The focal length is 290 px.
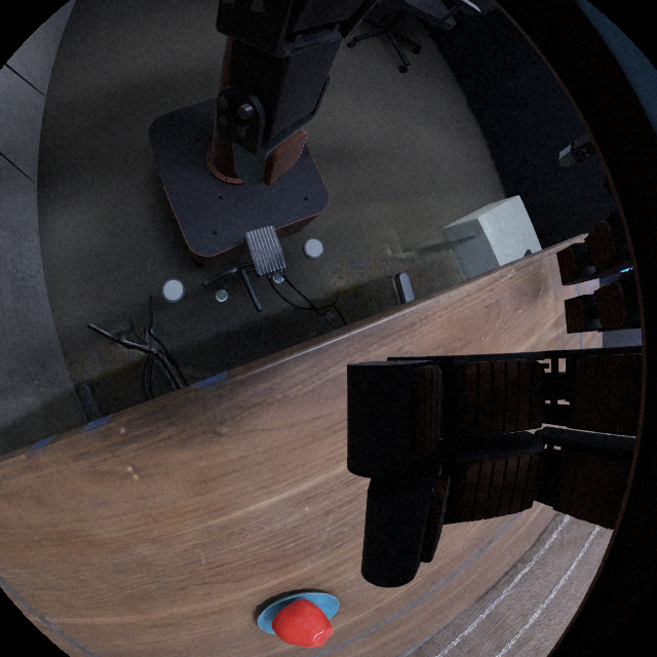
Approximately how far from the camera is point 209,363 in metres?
0.990

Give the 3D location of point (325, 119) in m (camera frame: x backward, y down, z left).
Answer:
(-1.105, -0.980, 0.012)

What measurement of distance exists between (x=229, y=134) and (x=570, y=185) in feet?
6.619

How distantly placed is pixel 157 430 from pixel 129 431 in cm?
2.2

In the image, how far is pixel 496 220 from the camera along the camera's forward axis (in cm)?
121.6

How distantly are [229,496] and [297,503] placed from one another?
5.9cm

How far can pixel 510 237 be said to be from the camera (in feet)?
4.169

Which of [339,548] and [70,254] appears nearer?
[339,548]

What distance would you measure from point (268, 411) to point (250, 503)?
0.277 ft

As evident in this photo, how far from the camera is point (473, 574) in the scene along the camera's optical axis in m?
0.363

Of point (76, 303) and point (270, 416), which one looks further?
point (76, 303)

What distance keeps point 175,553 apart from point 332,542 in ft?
0.497

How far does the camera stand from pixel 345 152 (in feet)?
3.780

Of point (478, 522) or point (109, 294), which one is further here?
point (109, 294)

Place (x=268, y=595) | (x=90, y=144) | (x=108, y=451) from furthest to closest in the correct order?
(x=90, y=144) > (x=268, y=595) > (x=108, y=451)

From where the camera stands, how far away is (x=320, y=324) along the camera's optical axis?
1151 mm

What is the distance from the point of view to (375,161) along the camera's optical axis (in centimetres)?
121.4

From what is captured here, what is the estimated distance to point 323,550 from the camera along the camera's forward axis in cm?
22.9

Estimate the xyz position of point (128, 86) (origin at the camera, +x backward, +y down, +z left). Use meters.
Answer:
(-0.732, -1.078, 0.890)

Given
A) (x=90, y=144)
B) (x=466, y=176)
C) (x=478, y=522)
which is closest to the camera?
(x=478, y=522)

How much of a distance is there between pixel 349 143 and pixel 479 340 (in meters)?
1.240

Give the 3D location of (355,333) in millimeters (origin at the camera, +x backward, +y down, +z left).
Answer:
(-228, 4, -22)

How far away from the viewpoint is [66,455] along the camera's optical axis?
0.140 meters
